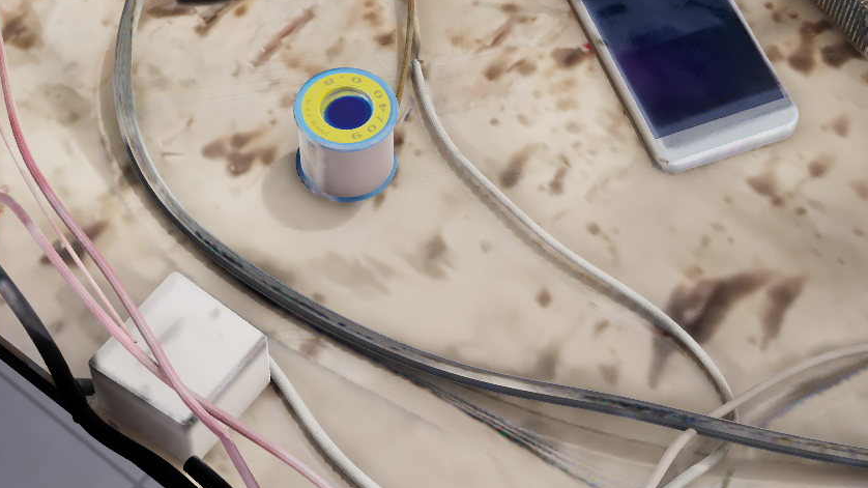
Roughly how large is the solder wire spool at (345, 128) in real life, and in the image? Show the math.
Actual size ≈ 6.4 cm
Edges: (345, 67), (345, 202)
Size in the image = 202 - 67 = 135 px
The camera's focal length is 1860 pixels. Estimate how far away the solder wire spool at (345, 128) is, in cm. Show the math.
Depth = focal length * actual size / size in the image = 1860 * 6.4 / 135 = 88.2 cm
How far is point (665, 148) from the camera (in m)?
0.888
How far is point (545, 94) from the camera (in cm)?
91.5
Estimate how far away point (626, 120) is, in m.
0.905
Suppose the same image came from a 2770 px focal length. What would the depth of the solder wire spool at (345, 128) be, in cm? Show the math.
Depth = focal length * actual size / size in the image = 2770 * 6.4 / 135 = 131.3 cm
